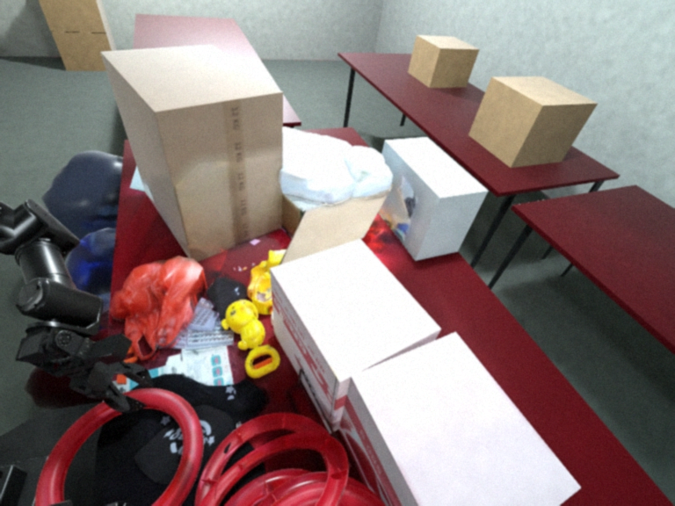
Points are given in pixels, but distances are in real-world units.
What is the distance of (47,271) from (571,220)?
6.441 ft

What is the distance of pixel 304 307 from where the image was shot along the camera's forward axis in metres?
0.75

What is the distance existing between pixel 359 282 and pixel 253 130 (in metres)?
0.56

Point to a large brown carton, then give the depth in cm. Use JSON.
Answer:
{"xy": [214, 155], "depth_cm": 99.0}

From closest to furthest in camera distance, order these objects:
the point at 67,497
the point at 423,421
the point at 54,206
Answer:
the point at 423,421 → the point at 67,497 → the point at 54,206

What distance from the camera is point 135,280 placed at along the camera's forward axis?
0.98 m

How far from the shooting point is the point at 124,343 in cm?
66.7

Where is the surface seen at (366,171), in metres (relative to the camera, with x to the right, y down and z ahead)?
(0.105, -0.291, 1.242)

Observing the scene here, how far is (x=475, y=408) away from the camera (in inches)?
24.82

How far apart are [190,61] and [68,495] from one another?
4.571ft

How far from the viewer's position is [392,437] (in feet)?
1.90

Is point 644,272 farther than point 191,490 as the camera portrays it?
Yes

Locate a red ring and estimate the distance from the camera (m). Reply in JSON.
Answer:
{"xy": [192, 433], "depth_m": 0.762}

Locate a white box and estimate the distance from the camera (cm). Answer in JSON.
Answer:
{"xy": [422, 193], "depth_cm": 120.7}

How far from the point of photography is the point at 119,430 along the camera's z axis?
0.80 meters

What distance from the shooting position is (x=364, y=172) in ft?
4.07

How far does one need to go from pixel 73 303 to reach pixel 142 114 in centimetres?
52.9

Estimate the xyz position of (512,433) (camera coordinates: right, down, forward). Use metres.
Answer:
(0.307, 0.316, 0.607)

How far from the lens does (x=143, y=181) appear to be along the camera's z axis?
1.35 m

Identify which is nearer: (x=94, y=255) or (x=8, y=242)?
(x=8, y=242)
